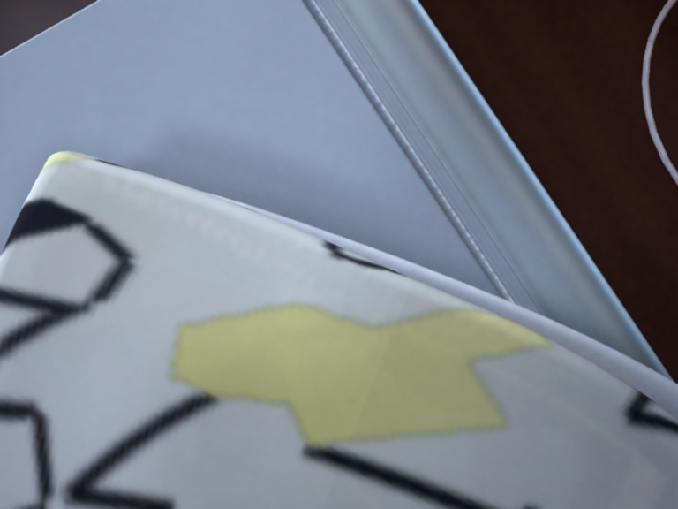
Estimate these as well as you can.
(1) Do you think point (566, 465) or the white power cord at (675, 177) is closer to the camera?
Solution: point (566, 465)
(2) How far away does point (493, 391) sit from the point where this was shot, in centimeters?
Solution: around 11.9 centimeters
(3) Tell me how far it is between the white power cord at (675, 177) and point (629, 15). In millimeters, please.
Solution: around 215 millimeters
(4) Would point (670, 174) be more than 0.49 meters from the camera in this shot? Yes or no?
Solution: yes
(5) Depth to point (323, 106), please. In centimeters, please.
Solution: around 17.2 centimeters
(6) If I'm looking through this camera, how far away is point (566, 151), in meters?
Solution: around 0.913 meters
